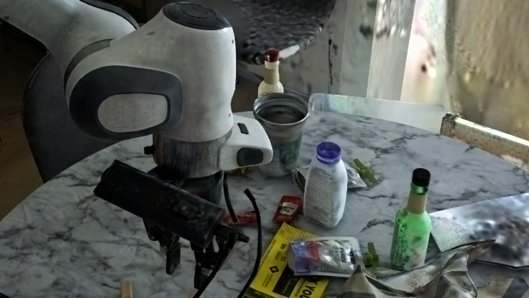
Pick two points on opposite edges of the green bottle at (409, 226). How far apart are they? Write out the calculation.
True size ≈ 4.9 cm
Edges: (394, 224), (430, 230)
Apparent size = sqrt((430 - 394)^2 + (230 - 224)^2) = 36 px
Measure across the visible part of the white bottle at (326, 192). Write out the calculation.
True size ≈ 6.5 cm
Edges: (304, 189), (346, 195)
Apparent size = sqrt((346 - 304)^2 + (195 - 189)^2) = 42 px
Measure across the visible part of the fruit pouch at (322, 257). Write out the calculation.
True size ≈ 11.4 cm
Edges: (286, 257), (364, 257)
Apparent size = 364 - 286 = 78 px
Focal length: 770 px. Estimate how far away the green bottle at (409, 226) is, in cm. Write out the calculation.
Depth = focal length * true size / apparent size = 770 * 4.9 / 36 = 104.8 cm
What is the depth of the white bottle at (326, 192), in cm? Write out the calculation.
Depth = focal length * true size / apparent size = 770 * 6.5 / 42 = 119.2 cm
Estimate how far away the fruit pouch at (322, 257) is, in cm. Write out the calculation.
Depth = focal length * true size / apparent size = 770 * 11.4 / 78 = 112.5 cm
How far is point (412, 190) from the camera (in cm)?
105.8
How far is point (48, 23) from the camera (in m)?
0.82
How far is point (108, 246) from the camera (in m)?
1.19
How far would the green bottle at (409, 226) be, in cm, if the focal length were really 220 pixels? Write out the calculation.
Depth = focal length * true size / apparent size = 220 * 4.9 / 36 = 29.9 cm
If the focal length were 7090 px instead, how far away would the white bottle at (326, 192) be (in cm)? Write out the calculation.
Depth = focal length * true size / apparent size = 7090 * 6.5 / 42 = 1097.3 cm
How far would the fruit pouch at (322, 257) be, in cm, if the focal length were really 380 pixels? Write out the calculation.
Depth = focal length * true size / apparent size = 380 * 11.4 / 78 = 55.5 cm
